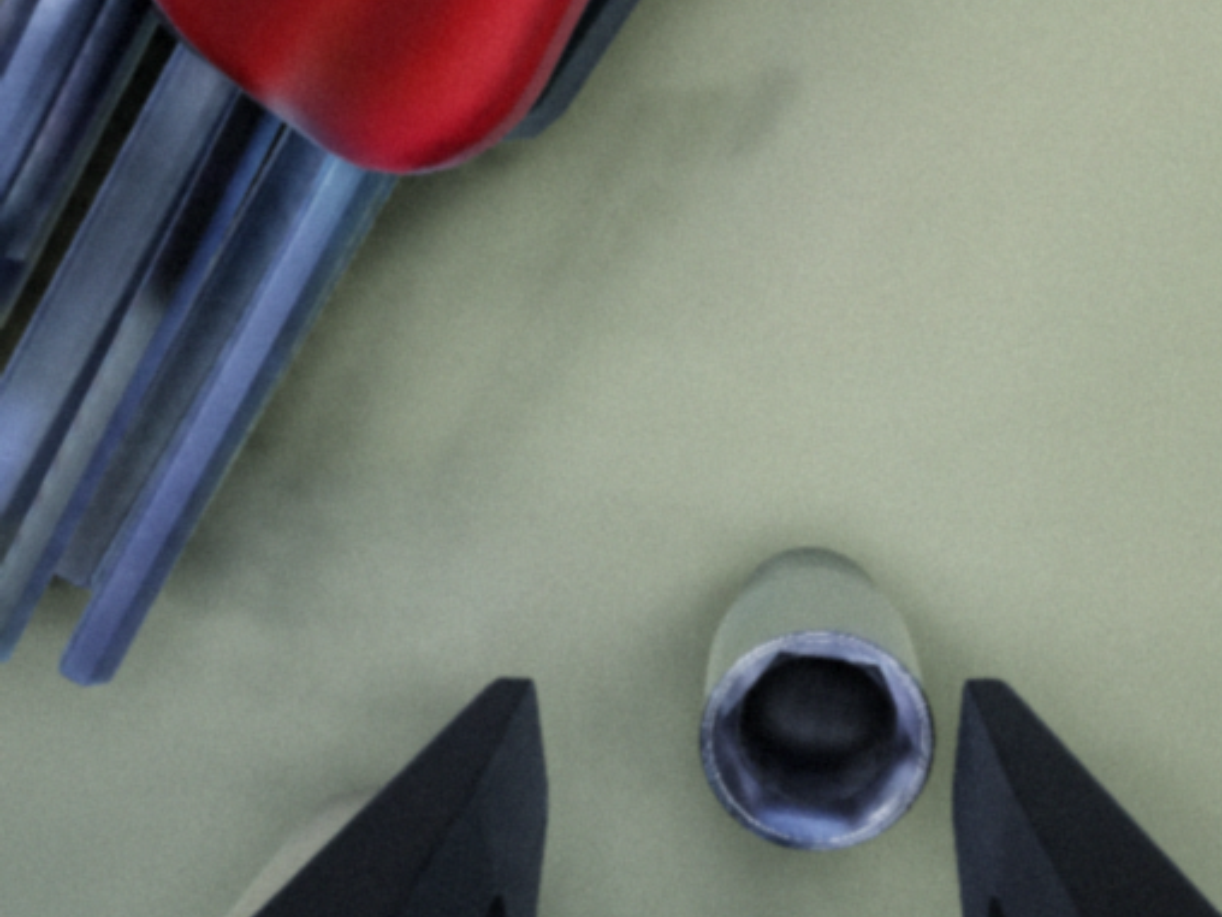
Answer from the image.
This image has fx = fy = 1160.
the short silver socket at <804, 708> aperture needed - 0.016m.
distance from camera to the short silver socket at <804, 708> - 0.094m.
